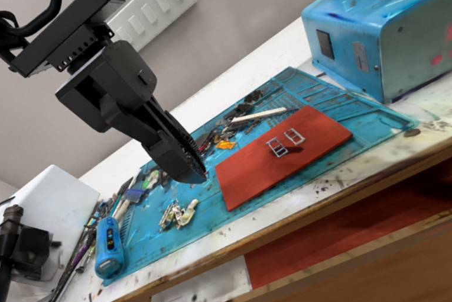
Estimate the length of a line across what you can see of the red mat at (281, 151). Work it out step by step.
Real size ≈ 17.5 cm
Opposite edges: (221, 190), (332, 119)
Size in pixels = √((332 − 221)² + (190 − 119)²) = 132 px
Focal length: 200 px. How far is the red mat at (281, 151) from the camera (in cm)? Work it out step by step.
Depth = focal length × real size / size in pixels = 200 × 17.5 / 132 = 26.5 cm
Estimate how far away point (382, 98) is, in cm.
22.9
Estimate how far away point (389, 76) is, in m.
0.212
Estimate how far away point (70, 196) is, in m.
0.456
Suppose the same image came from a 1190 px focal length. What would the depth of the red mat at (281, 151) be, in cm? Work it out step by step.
Depth = focal length × real size / size in pixels = 1190 × 17.5 / 132 = 157.8 cm
